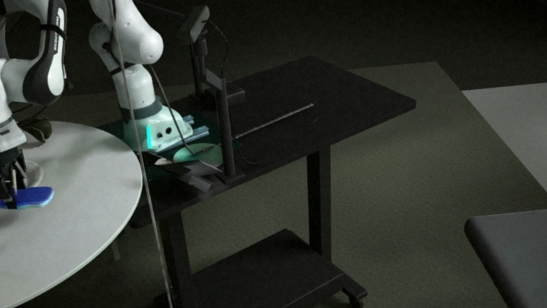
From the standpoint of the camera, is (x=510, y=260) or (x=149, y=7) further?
(x=149, y=7)

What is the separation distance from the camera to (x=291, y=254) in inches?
103.45

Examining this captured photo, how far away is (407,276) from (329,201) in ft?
1.861

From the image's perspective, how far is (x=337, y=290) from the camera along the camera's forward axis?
2.527m

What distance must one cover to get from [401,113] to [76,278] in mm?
1725

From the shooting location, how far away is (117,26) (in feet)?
5.517

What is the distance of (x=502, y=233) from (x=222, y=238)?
5.501ft

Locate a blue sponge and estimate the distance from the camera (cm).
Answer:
(33, 197), 143.2 cm

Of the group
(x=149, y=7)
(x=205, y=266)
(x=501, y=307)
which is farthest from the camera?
(x=205, y=266)

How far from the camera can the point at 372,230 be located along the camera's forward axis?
3.042 m

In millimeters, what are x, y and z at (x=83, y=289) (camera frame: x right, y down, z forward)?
(-884, 629, 2789)

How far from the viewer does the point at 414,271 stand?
277.4 cm

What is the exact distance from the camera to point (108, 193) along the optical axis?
1544 mm

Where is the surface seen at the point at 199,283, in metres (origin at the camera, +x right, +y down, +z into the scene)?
(-0.306, 0.537, 2.502)

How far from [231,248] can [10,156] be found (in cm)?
173.7

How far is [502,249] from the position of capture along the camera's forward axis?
158.1 centimetres

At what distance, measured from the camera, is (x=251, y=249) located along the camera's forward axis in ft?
8.765

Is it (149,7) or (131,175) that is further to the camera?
(149,7)
